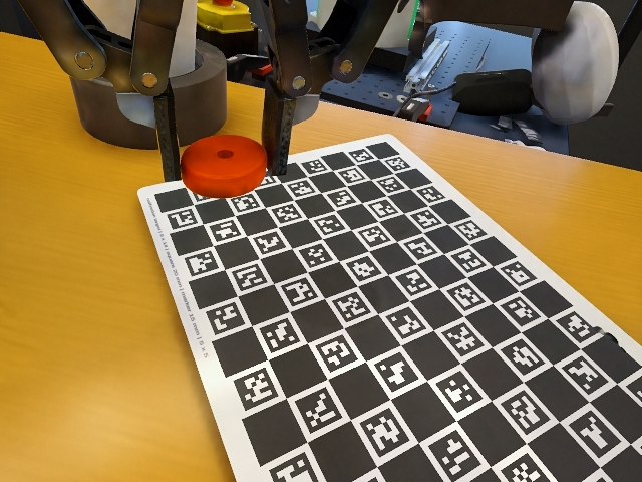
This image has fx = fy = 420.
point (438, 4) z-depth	50 cm
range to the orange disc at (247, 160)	18 cm
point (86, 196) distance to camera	27 cm
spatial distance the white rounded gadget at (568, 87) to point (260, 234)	44 cm
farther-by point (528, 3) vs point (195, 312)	26 cm
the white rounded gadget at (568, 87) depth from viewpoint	49 cm
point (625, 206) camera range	35 cm
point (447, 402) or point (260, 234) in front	point (447, 402)
